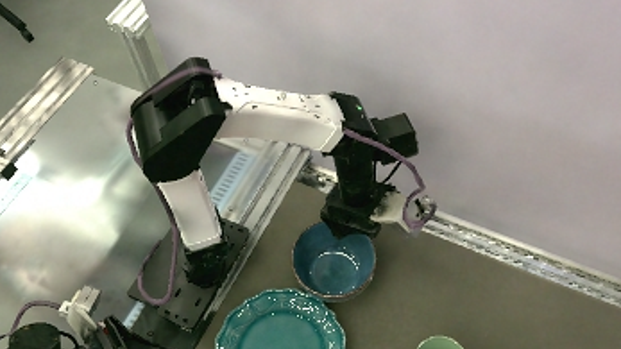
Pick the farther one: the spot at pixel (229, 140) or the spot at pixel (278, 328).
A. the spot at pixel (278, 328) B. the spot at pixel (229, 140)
B. the spot at pixel (229, 140)
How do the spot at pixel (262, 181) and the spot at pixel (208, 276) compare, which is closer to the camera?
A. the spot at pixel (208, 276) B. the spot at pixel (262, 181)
A. the spot at pixel (208, 276)
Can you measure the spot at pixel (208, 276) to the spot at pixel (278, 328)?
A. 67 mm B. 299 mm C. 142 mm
C. 142 mm
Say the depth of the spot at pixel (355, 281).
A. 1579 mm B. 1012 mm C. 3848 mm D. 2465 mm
B. 1012 mm
